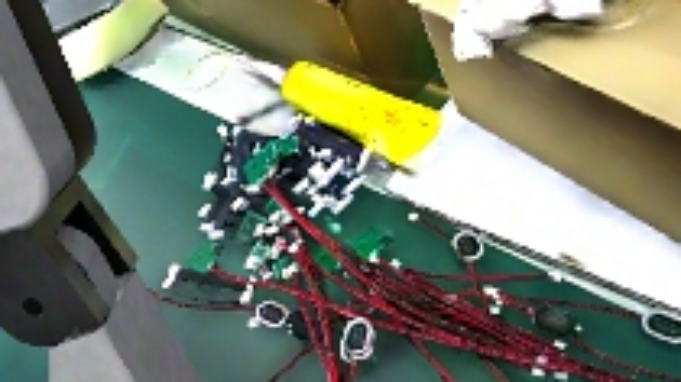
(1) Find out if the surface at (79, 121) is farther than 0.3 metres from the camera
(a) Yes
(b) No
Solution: b
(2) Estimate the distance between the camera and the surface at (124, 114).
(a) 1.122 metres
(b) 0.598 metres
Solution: b
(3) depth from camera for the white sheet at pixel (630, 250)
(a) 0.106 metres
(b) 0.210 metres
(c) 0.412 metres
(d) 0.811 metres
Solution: c
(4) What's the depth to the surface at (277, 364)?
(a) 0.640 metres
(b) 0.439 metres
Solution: b
